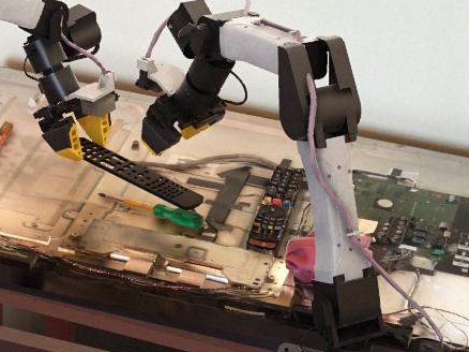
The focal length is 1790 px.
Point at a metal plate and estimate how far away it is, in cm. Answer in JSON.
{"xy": [155, 242], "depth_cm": 277.0}
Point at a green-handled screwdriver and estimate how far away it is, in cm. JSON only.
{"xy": [157, 210], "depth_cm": 283.5}
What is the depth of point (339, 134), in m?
2.393
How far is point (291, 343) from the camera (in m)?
2.524
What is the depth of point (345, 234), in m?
2.388
